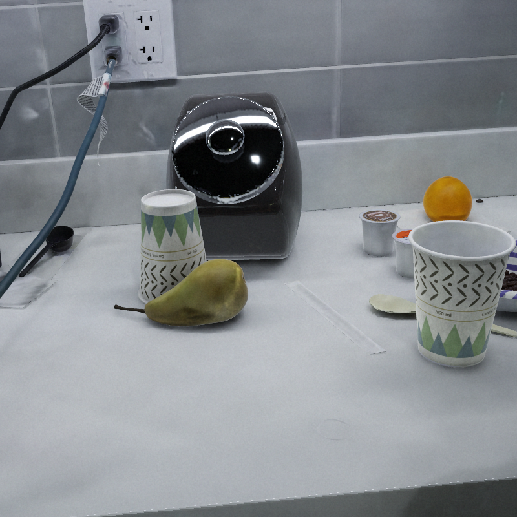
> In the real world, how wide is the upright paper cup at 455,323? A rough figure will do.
about 7 cm
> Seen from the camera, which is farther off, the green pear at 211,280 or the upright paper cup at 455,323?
the green pear
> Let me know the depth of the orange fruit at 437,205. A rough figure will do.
about 94 cm
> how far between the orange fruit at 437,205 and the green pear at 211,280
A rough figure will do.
about 39 cm
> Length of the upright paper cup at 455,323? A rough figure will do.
about 13 cm
